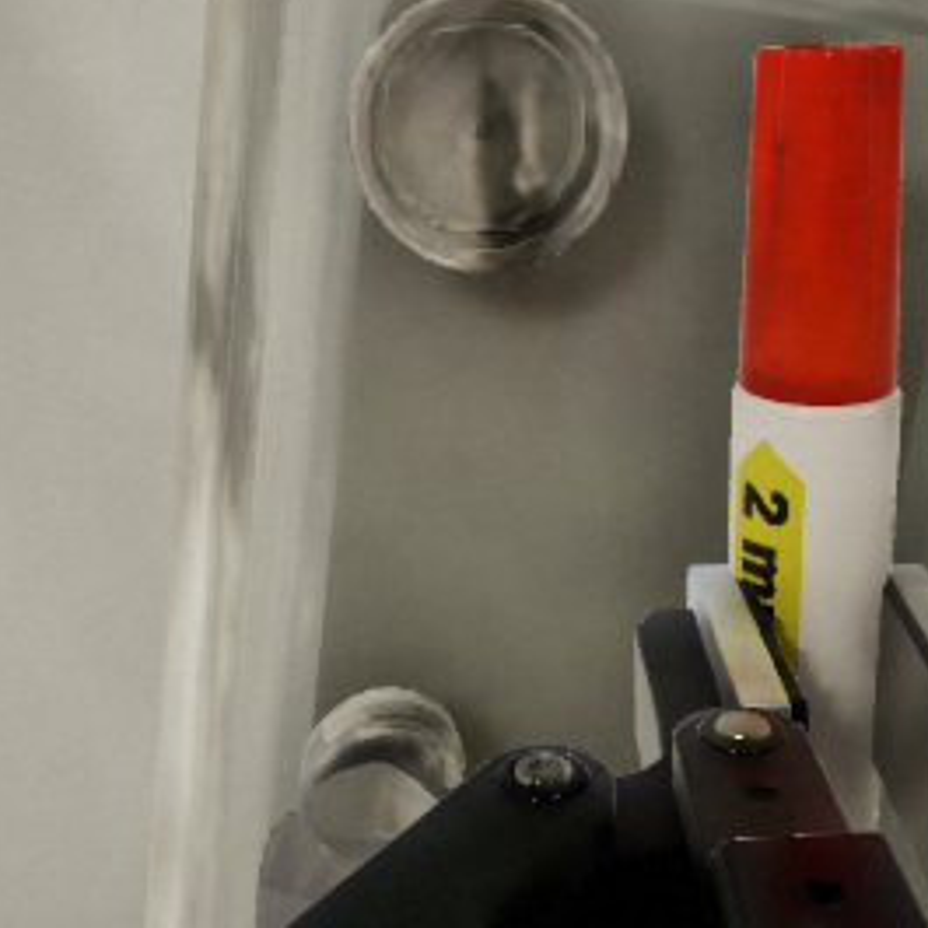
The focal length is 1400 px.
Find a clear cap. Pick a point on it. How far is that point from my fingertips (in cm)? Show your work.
Where the fingertips would meet: at (798, 639), depth ≈ 16.9 cm
Clear cap: at (485, 82), depth ≈ 16.3 cm
Ahead = object depth − fingertip depth = 16.3 − 16.9 = -0.6 cm
Right of the fingertips ≈ -3.8 cm
Down from the fingertips ≈ -6.6 cm
Straight-line distance = √(ahead² + right² + down²) = √((-0.6)² + (-3.8)² + (-6.6)²) = 7.6 cm
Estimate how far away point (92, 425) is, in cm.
16.8
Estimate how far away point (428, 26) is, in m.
0.16
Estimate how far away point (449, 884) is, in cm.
10.3
